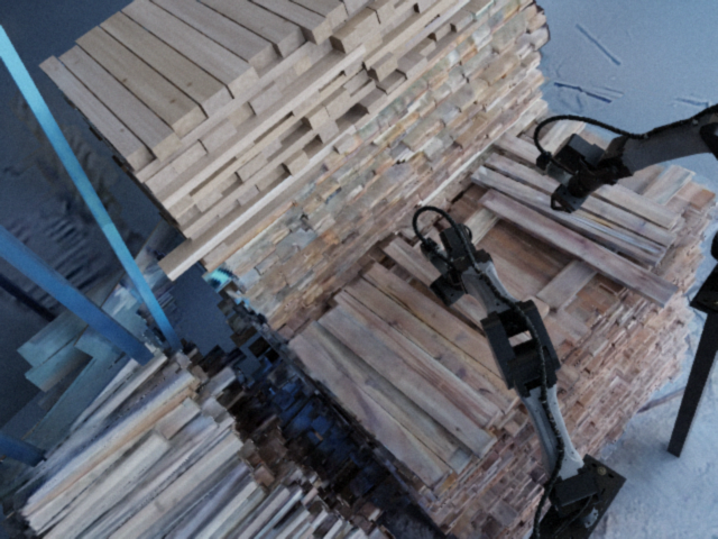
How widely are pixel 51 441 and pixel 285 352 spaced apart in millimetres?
770

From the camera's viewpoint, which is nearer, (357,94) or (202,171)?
(202,171)

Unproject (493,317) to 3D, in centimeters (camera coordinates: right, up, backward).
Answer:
(21.7, -7.7, -100.1)

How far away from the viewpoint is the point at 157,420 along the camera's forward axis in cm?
166.3

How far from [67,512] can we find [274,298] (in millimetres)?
786

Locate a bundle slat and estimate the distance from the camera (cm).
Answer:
(388, 365), 141.4 cm

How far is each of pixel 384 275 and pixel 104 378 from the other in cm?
87.2

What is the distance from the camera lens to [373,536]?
1523mm

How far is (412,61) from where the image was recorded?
4.525 ft

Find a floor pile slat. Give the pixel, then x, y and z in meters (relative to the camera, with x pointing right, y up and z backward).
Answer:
(227, 485), at (-0.339, -0.555, -1.587)

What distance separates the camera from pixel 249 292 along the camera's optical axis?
4.793 ft

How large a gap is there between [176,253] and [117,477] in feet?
2.33

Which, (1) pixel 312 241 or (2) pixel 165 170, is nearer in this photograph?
(2) pixel 165 170

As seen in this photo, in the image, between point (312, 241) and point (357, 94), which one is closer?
point (357, 94)

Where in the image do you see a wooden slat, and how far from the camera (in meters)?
[95,117], 1.205 meters

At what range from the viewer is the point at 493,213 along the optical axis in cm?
160.7

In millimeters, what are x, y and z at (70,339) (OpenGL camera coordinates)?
(-879, -213, -1879)

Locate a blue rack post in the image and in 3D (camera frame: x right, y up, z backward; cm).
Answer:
(148, 299), at (-59.6, -8.4, -174.8)

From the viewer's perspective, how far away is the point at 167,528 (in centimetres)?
157.7

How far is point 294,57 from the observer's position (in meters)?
1.20

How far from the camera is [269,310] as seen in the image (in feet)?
4.88
